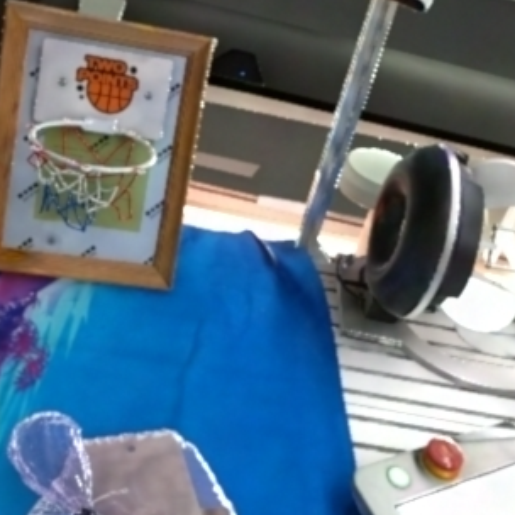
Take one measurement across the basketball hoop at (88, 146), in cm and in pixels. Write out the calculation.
Real size ≈ 34.6 cm
Endpoints: (65, 277), (111, 18)
Size in pixels = sqrt((111 - 65)^2 + (277 - 18)^2) = 263 px
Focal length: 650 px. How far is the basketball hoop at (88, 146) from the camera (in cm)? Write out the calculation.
Depth = focal length * real size / size in pixels = 650 * 34.6 / 263 = 85.5 cm
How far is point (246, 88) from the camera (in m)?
1.64
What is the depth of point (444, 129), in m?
1.69
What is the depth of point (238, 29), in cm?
203.4
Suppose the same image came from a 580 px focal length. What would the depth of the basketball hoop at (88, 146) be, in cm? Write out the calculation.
Depth = focal length * real size / size in pixels = 580 * 34.6 / 263 = 76.3 cm
